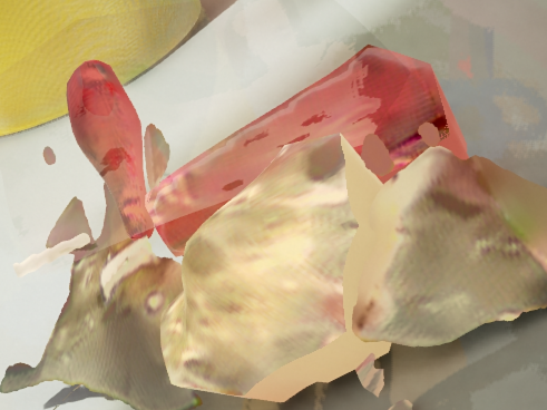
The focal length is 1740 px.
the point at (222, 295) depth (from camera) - 402 millimeters
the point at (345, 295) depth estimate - 401 millimeters
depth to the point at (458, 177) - 416 millimeters
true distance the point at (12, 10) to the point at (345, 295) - 297 millimeters
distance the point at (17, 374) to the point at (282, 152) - 97 millimeters
